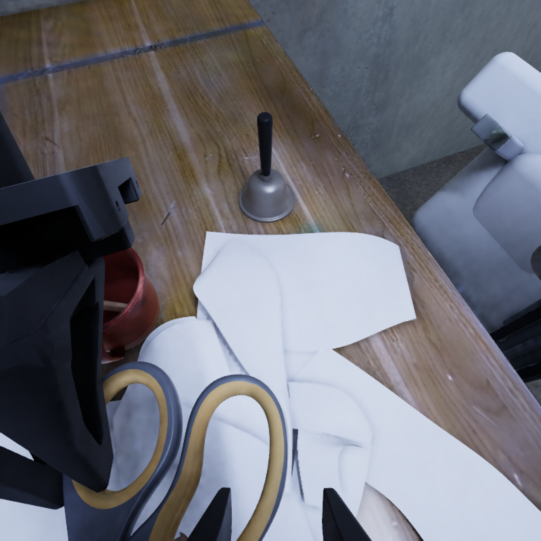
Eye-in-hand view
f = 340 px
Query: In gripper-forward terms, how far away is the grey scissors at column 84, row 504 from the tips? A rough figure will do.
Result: 1 cm
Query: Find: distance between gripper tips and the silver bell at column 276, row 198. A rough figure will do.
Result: 34 cm
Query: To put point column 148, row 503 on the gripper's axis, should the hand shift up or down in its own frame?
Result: Down
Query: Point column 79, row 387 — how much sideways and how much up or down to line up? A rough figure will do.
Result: Left 7 cm; up 2 cm
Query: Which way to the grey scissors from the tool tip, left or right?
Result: Left
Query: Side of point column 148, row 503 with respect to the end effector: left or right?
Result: Left
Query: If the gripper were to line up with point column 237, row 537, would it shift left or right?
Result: Left
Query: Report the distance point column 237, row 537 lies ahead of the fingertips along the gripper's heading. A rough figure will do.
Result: 13 cm
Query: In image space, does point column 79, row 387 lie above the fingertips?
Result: Yes
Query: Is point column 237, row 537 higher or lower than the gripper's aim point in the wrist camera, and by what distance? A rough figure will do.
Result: Down 17 cm
